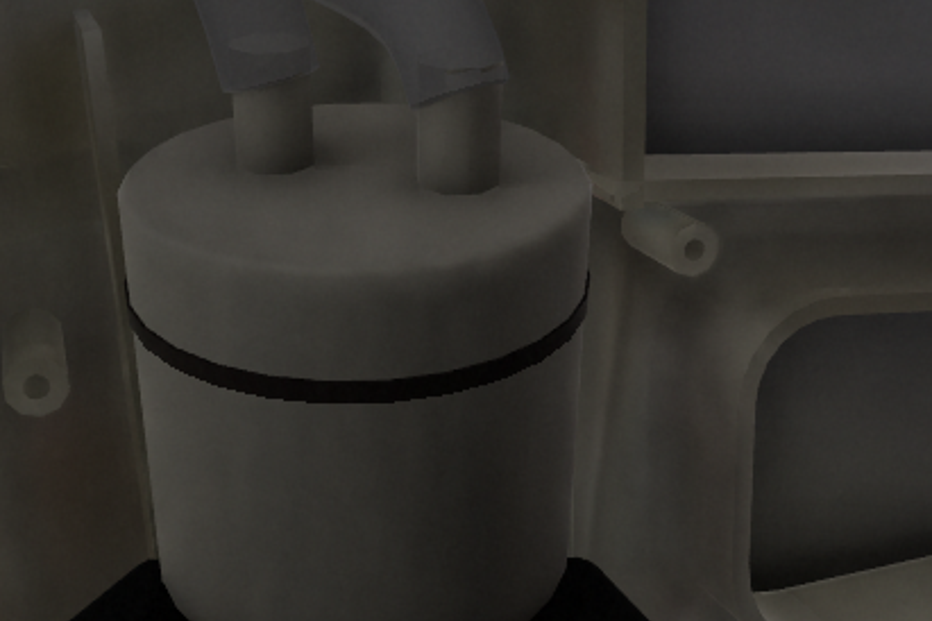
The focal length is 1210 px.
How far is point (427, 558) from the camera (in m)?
0.066
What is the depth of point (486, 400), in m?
0.063
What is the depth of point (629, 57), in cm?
10.3
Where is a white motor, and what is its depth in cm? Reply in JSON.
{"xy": [427, 304], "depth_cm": 5.9}
